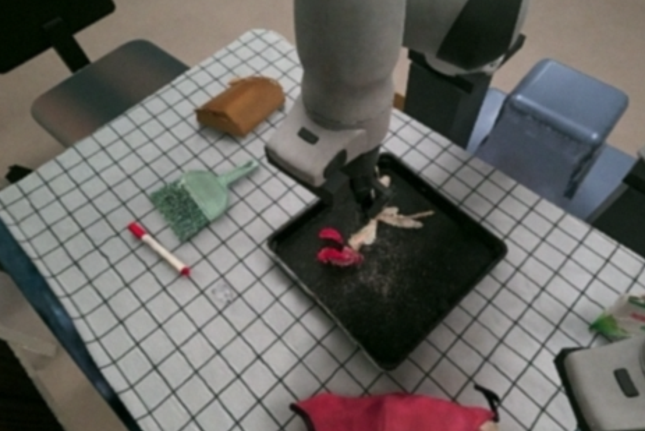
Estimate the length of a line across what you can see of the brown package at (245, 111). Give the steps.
Real size: about 9.7 cm
Edge pixels: (227, 88), (257, 126)
Apparent size = sqrt((257 - 227)^2 + (126 - 88)^2) = 48 px
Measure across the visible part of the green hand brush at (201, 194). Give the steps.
Real size: about 19.0 cm
Edge pixels: (166, 218), (256, 159)
Apparent size = sqrt((256 - 166)^2 + (218 - 159)^2) = 108 px
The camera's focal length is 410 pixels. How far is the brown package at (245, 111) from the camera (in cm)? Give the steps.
Distance = focal length * real size / apparent size = 410 * 9.7 / 48 = 82.9 cm
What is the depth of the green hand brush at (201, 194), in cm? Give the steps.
Distance = focal length * real size / apparent size = 410 * 19.0 / 108 = 72.1 cm
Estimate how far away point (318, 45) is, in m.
0.299
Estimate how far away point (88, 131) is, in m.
1.126
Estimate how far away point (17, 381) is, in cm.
99.1
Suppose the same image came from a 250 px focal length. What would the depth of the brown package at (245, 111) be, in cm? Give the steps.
Distance = focal length * real size / apparent size = 250 * 9.7 / 48 = 50.5 cm
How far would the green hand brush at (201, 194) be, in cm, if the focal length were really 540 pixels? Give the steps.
Distance = focal length * real size / apparent size = 540 * 19.0 / 108 = 95.0 cm
